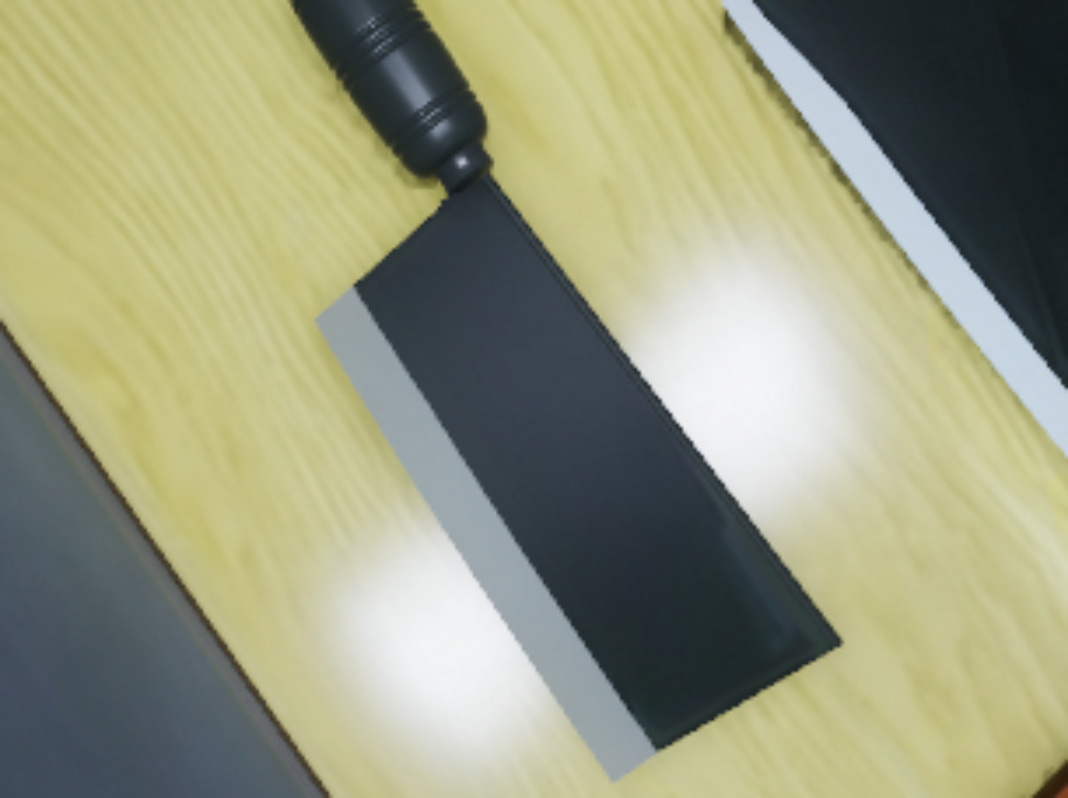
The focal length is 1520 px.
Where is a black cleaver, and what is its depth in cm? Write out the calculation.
Location: (498, 369)
Opposite edges: (377, 423), (577, 290)
Size in the image = √((577 − 377)² + (423 − 290)²) = 240 px
Real size ≈ 7.5 cm
Depth = focal length × real size ÷ size in the image = 1520 × 7.5 ÷ 240 = 47.5 cm
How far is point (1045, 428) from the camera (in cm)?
47.3
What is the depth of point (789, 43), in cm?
46.9
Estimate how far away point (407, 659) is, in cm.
49.4
